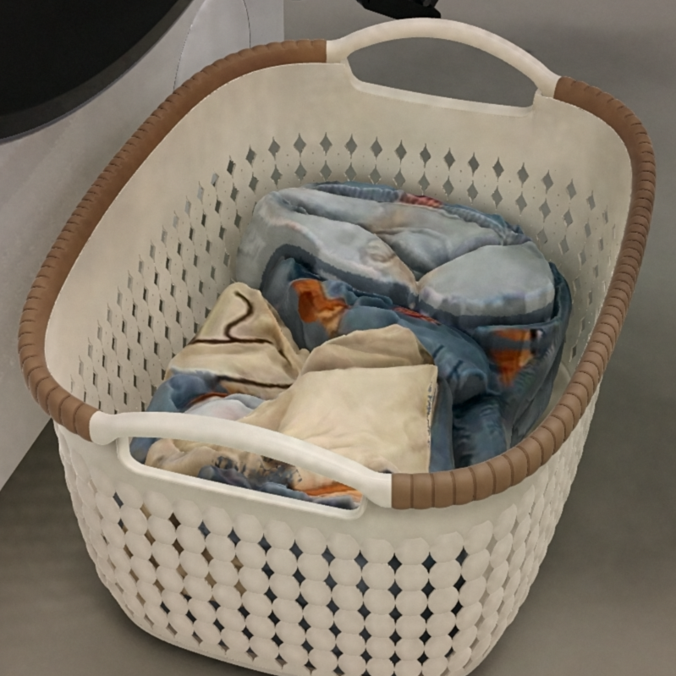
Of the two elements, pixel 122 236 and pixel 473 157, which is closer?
pixel 122 236

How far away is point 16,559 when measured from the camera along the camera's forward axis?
89.1 centimetres

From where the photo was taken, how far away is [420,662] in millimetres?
796

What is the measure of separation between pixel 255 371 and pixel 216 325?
0.113 ft

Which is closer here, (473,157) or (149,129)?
(149,129)

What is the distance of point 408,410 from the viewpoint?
2.708ft

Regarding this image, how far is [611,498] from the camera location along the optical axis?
0.915m

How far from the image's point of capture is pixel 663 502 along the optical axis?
913 mm

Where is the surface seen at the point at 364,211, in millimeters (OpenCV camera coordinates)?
(13, -62, 953)

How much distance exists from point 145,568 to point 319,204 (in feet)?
0.757

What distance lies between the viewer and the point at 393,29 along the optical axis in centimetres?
92.4

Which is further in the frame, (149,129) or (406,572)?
(149,129)

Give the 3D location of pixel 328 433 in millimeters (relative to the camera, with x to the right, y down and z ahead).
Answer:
(-4, 39, 799)

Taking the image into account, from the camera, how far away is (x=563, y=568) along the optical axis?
0.881m

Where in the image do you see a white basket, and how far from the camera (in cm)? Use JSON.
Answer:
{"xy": [497, 495], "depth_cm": 73.4}

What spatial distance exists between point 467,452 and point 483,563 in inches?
4.91

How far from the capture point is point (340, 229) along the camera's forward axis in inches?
36.40

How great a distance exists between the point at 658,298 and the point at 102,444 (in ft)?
1.300
